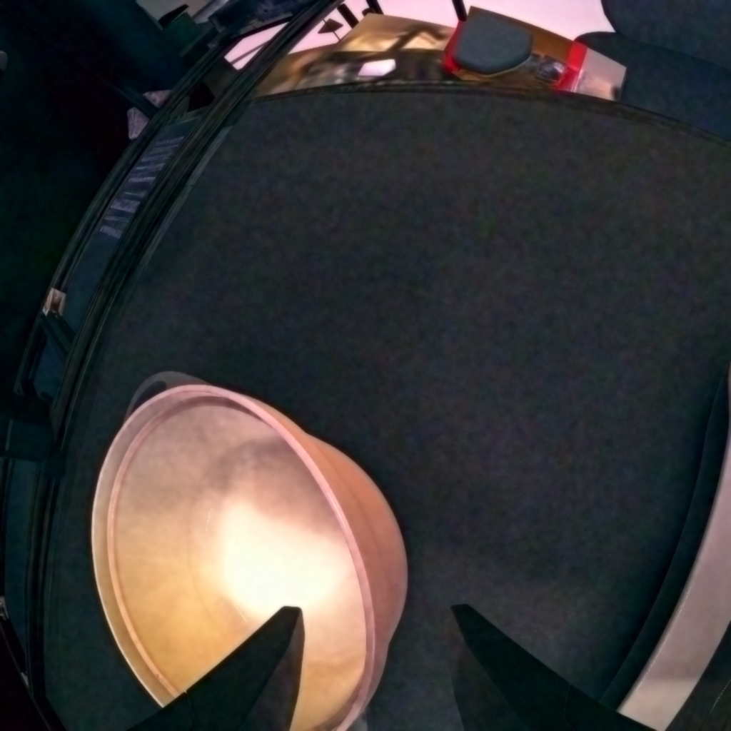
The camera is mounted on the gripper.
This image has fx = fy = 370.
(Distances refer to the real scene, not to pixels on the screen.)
How far off is the point at 332,350 from the point at 601,582? around 13.5 centimetres
Next, the distance between the point at 143,452 and the point at 696,234. around 23.3 centimetres
At what distance from the camera does the point at 601,582 appear? around 8.9 centimetres
Tell me how far into the scene the point at 332,350 sits, measured from the camera. around 15.2 centimetres
Estimate the true distance between the point at 185,273 and the point at 681,288. around 25.9 centimetres
depth check: the point at 185,273 vs the point at 696,234, which is farther the point at 185,273
